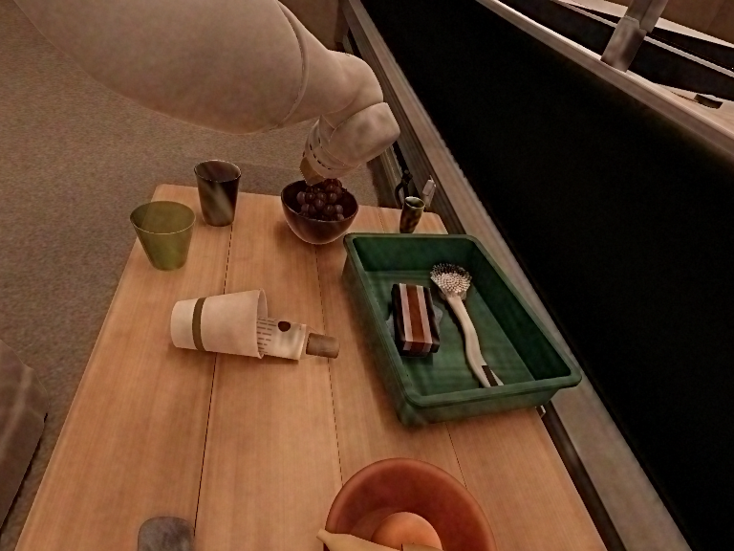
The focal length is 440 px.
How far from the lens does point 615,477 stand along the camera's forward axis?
60.5cm

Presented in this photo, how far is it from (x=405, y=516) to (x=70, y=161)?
1.798 m

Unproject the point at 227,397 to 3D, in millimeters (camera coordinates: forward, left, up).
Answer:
(559, 172, -152)

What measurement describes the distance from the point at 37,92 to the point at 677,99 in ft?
7.970

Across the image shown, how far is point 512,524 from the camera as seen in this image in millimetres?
504

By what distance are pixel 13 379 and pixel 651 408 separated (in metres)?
1.063

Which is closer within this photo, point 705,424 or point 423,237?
point 705,424

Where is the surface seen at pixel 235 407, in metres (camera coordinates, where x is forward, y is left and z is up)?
(0.550, 0.160, -0.162)

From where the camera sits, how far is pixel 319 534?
38.8 cm

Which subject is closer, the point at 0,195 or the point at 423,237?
the point at 423,237

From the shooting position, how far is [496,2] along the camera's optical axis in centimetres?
110.8

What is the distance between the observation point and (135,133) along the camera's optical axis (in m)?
1.927

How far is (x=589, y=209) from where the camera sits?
0.804 meters

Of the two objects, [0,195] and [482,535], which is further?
[0,195]

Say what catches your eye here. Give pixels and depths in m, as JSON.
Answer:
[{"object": "dark cup", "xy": [211, 191], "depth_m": 0.757}, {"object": "white brush", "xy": [449, 276], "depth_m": 0.769}, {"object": "white cup", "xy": [210, 317], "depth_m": 0.561}, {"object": "white bottle", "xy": [300, 347], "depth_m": 0.593}]

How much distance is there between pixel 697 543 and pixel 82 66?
0.806 meters

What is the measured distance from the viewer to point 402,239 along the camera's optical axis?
2.545 feet

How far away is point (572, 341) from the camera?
2.701ft
